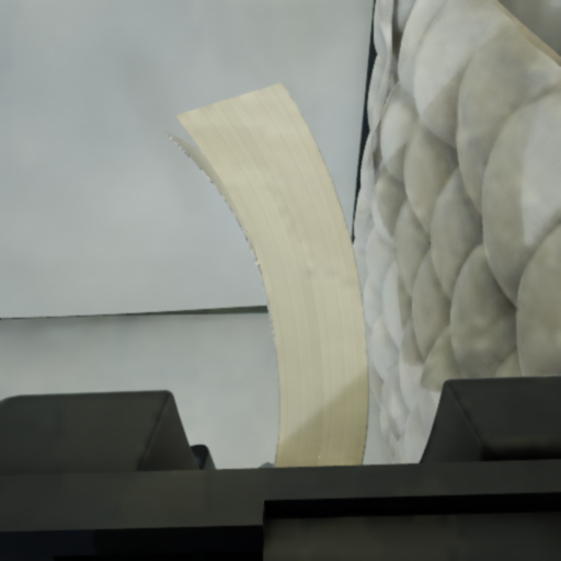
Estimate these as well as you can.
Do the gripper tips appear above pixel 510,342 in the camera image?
no

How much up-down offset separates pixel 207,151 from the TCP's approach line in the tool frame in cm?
up: 10 centimetres

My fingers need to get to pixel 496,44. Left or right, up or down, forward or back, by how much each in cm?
right: 9 centimetres / up: 12 centimetres / forward: 13 centimetres

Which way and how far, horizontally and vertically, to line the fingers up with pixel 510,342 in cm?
right: 9 centimetres / up: 1 centimetre

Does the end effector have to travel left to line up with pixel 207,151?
yes

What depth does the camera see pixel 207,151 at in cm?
12 centimetres

